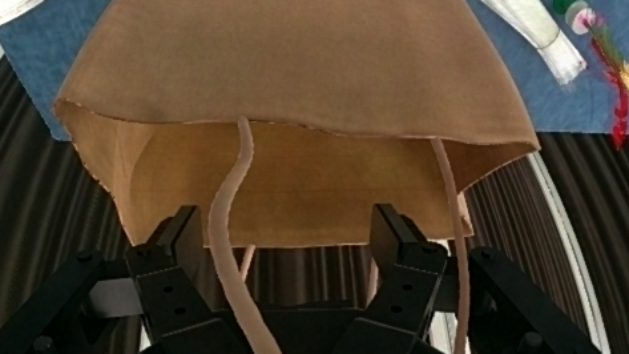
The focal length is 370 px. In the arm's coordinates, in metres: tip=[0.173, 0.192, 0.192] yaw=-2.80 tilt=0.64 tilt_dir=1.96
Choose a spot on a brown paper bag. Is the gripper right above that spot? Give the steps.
Brown paper bag: at (354, 47)
Spot straight below the gripper: (274, 7)
Error right in the image ≈ 0.033 m
Error up in the image ≈ 0.043 m (measured in the arm's xy plane; from this camera angle, the point appears below the landing spot)
Image right, in the arm's axes = (cos(yaw), sin(yaw)) = (cos(-2.80), sin(-2.80)) = (-0.942, -0.335)
Image up, in the arm's axes = (-sin(yaw), cos(yaw)) = (0.335, -0.942)
Move = error right × image right + error up × image up = 0.033 × (-0.942, -0.335) + 0.043 × (0.335, -0.942) = (-0.017, -0.052) m
Target = tip + move = (0.173, 0.192) + (-0.017, -0.052) = (0.156, 0.140) m
Length of the move = √((-0.017)² + (-0.052)²) = 0.055 m
Lined up (within 0.02 m)? 0.055 ≥ 0.02, so no
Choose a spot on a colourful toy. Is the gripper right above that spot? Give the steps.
Colourful toy: at (607, 64)
Spot straight below the gripper: (274, 7)
Error right in the image ≈ 0.336 m
Error up in the image ≈ -0.016 m
Image right, in the arm's axes = (cos(yaw), sin(yaw)) = (cos(-2.80), sin(-2.80)) = (-0.942, -0.335)
Image up, in the arm's axes = (-sin(yaw), cos(yaw)) = (0.335, -0.942)
Move = error right × image right + error up × image up = 0.336 × (-0.942, -0.335) + (-0.016) × (0.335, -0.942) = (-0.322, -0.097) m
Target = tip + move = (0.173, 0.192) + (-0.322, -0.097) = (-0.149, 0.095) m
Length of the move = √((-0.322)² + (-0.097)²) = 0.336 m
Lined up (within 0.02 m)? 0.336 ≥ 0.02, so no
